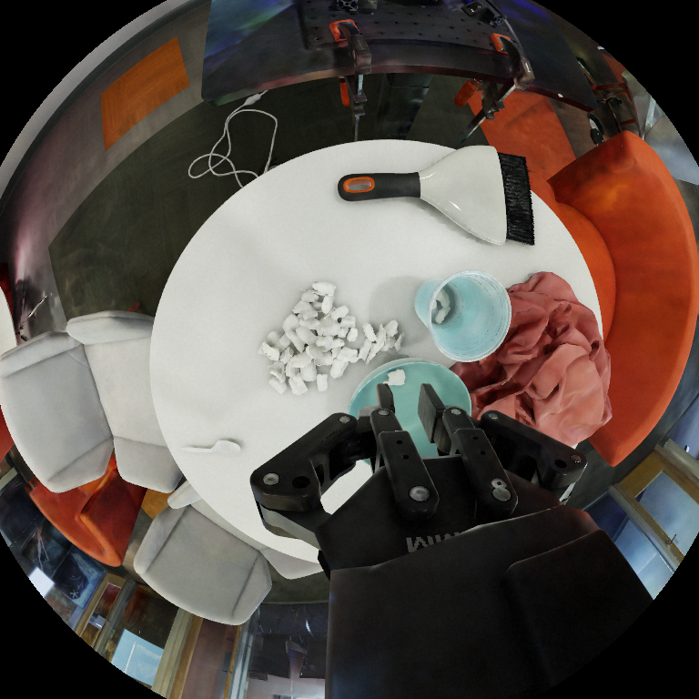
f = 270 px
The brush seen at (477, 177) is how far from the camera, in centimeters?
That's 27.7 cm.
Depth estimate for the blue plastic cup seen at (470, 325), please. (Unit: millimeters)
Approximately 312 mm.
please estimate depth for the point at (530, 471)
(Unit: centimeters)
That's 10.1 cm.
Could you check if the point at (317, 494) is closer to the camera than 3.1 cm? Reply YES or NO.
NO.
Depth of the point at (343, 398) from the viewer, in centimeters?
It's roughly 40.0 cm from the lens.
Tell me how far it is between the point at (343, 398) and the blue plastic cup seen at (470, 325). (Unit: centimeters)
It comes to 20.7 cm.
